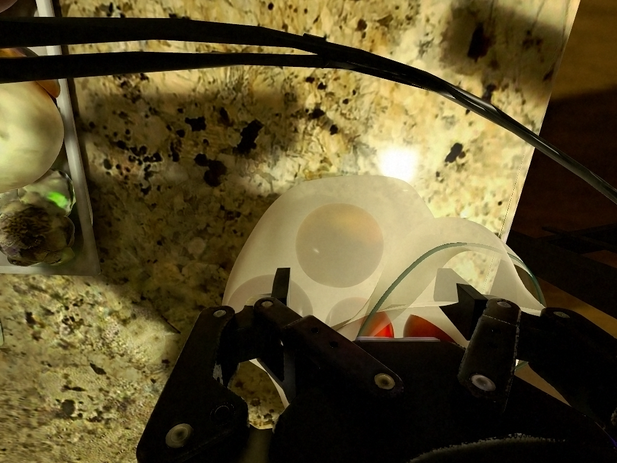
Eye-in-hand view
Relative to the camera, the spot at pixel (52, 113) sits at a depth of 17 centimetres.
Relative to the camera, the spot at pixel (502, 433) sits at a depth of 6 centimetres.
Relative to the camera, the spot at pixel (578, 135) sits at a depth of 109 centimetres.
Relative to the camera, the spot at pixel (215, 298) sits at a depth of 26 centimetres.
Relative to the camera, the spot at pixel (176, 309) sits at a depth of 26 centimetres.
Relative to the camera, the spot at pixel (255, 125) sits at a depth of 21 centimetres.
